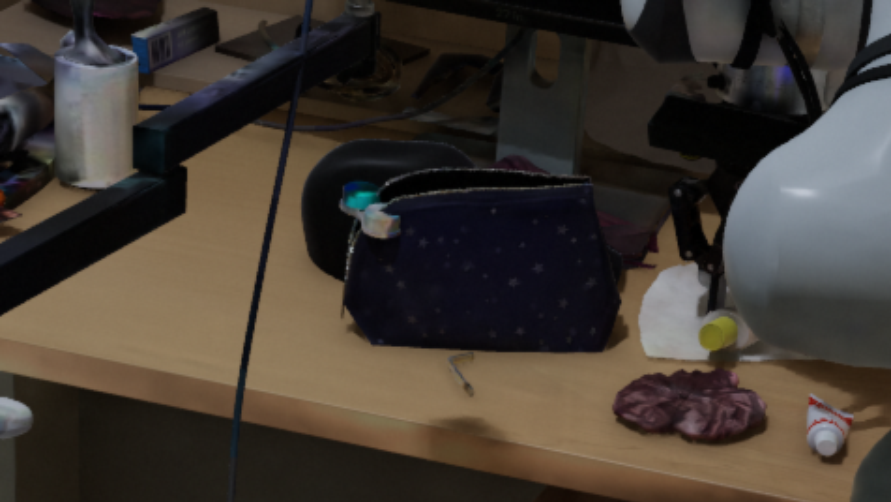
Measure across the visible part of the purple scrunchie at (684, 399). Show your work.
True size ≈ 11.1 cm
Edges: (612, 404), (766, 404)
Size in the image = 766 - 612 = 154 px
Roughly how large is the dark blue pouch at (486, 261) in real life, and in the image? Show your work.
True size ≈ 19.4 cm
Edges: (346, 261), (612, 261)
Size in the image = 612 - 346 = 266 px
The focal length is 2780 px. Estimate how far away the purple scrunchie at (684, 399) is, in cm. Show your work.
Depth = focal length × true size / size in the image = 2780 × 11.1 / 154 = 200.4 cm
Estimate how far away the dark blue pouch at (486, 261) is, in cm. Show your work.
Depth = focal length × true size / size in the image = 2780 × 19.4 / 266 = 202.8 cm
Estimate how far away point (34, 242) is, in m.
1.299
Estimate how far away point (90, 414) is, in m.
2.989
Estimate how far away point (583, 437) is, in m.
1.927
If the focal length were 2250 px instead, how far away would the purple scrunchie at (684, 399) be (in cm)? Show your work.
Depth = focal length × true size / size in the image = 2250 × 11.1 / 154 = 162.2 cm
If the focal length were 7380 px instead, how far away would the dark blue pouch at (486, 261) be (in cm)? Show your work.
Depth = focal length × true size / size in the image = 7380 × 19.4 / 266 = 538.2 cm
